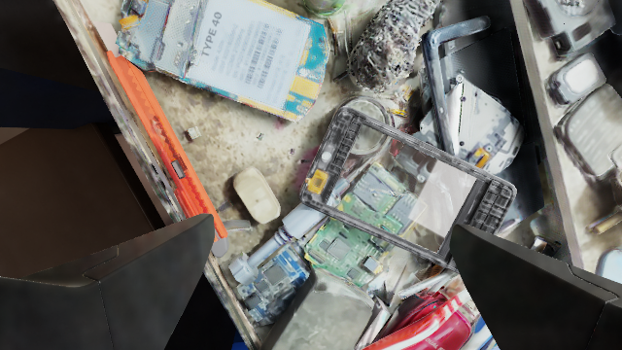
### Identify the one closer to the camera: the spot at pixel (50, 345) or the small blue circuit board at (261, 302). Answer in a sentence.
Measured from the camera, the closer of the spot at pixel (50, 345) and the small blue circuit board at (261, 302) is the spot at pixel (50, 345).

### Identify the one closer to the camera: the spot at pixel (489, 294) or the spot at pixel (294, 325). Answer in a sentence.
Measured from the camera, the closer of the spot at pixel (489, 294) and the spot at pixel (294, 325) is the spot at pixel (489, 294).

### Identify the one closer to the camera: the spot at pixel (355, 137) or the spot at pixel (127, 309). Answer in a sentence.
Measured from the camera, the closer of the spot at pixel (355, 137) and the spot at pixel (127, 309) is the spot at pixel (127, 309).

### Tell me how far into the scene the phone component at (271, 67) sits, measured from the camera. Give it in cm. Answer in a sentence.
The estimated depth of the phone component at (271, 67) from the camera is 17.5 centimetres.

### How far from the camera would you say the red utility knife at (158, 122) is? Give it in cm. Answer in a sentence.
The estimated depth of the red utility knife at (158, 122) from the camera is 17.2 centimetres.

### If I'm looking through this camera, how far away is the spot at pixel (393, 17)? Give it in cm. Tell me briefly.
The depth of the spot at pixel (393, 17) is 16.1 centimetres.

